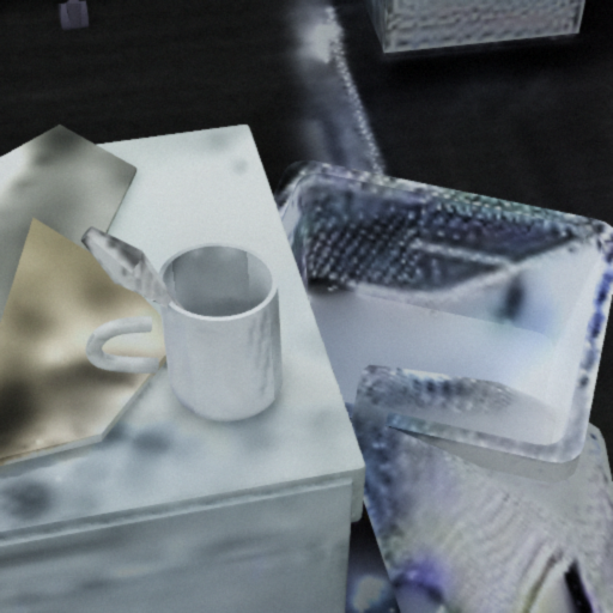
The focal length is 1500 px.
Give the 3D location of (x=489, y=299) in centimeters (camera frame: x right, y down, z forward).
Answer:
(20.4, -0.7, 168.0)

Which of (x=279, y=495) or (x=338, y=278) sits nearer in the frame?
(x=279, y=495)

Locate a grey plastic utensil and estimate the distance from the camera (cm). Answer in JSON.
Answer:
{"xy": [114, 253], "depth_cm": 81.9}

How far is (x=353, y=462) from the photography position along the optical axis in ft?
2.852

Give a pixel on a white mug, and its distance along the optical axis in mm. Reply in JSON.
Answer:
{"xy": [216, 333], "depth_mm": 841}

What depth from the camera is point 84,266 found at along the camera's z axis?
97.2 centimetres

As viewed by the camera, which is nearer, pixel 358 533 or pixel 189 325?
pixel 189 325

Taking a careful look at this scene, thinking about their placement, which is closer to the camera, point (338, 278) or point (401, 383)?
point (401, 383)

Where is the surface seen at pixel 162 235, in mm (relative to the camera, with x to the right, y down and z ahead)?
(-97, -48, 1011)

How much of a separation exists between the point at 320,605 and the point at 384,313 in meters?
0.778

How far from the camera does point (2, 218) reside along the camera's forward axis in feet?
3.328

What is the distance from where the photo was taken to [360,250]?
1.675 meters

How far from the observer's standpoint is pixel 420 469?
4.511ft

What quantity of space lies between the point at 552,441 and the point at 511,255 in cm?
25.3

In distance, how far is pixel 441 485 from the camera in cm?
137.3

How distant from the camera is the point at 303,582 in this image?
3.022ft

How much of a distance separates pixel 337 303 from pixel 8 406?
0.844m

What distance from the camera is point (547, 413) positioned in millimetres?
1496

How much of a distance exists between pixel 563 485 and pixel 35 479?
714 mm
